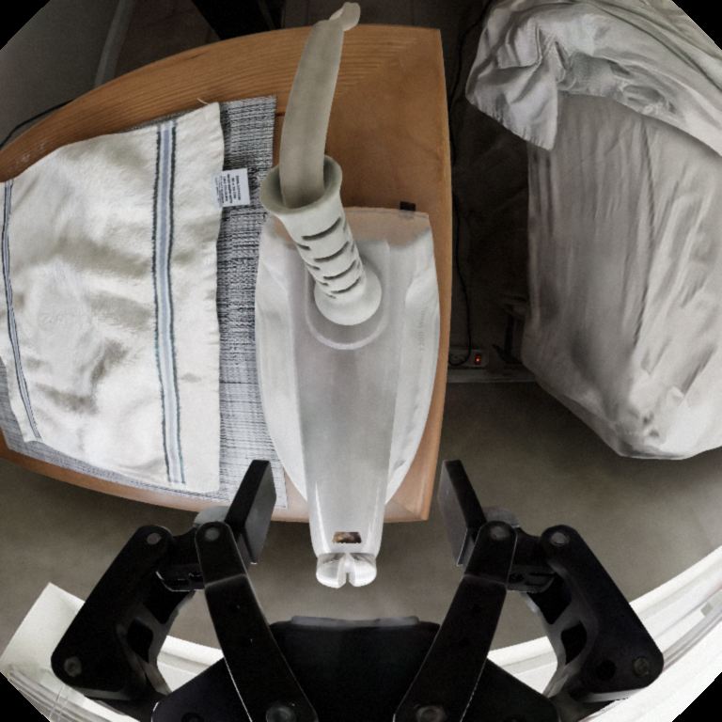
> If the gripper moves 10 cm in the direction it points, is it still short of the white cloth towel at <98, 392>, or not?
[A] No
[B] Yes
A
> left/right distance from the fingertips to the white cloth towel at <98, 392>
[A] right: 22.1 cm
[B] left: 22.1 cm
B
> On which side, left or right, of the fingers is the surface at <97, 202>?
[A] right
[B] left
B
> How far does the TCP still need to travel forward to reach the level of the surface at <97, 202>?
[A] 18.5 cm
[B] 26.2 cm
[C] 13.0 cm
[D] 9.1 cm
D
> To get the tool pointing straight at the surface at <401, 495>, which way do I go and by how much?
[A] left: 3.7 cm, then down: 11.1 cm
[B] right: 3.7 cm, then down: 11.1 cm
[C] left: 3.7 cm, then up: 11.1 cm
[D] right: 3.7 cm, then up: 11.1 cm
B
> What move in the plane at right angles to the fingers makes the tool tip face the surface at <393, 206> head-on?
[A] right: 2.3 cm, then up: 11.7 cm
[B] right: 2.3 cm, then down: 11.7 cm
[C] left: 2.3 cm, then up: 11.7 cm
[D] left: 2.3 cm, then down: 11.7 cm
A
